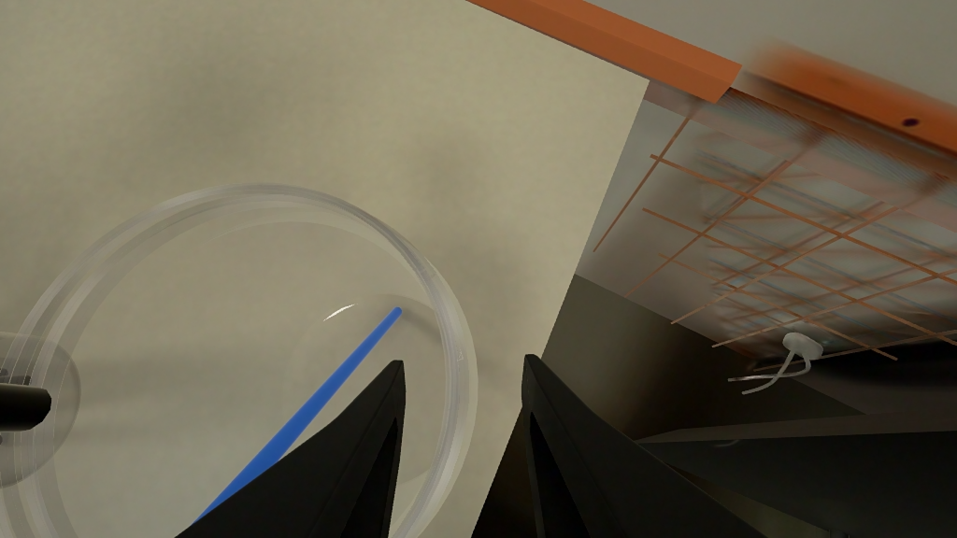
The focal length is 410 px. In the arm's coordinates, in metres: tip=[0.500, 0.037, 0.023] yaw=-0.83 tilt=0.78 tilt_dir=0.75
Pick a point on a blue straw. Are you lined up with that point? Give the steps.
Blue straw: pixel (310, 407)
Where the gripper would land if lowered straight down: (464, 376)
Offset right in the picture: about -0.062 m
Offset up in the picture: about -0.011 m
Picture right, in the arm's axes = (cos(yaw), sin(yaw)) = (cos(-0.83), sin(-0.83)) = (0.675, -0.738)
Picture up, in the arm's axes = (-sin(yaw), cos(yaw)) = (0.738, 0.675)
Move = offset right * picture right + offset up * picture up = -0.062 * (0.675, -0.738) + (-0.011) * (0.738, 0.675) = (-0.050, 0.038) m
New position = tip + move = (0.500, 0.037) + (-0.050, 0.038) = (0.450, 0.075) m
Distance to move = sqrt((-0.050)^2 + 0.038^2) = 0.063 m
Lined up (within 0.02 m)? 0.063 >= 0.02, so no
